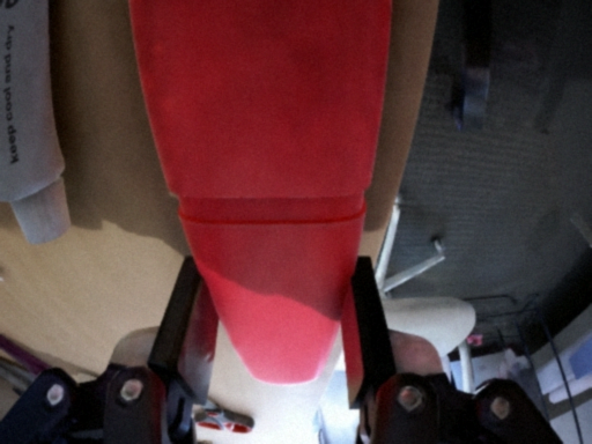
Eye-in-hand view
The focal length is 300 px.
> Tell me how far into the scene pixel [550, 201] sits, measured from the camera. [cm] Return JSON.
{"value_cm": 104.8}
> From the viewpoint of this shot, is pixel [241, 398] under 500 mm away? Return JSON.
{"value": true}
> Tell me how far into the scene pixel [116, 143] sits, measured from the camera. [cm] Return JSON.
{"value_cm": 6.9}
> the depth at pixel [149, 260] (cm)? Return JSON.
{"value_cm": 10.1}
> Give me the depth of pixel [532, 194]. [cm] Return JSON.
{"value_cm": 102.6}
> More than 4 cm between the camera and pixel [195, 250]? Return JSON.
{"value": true}
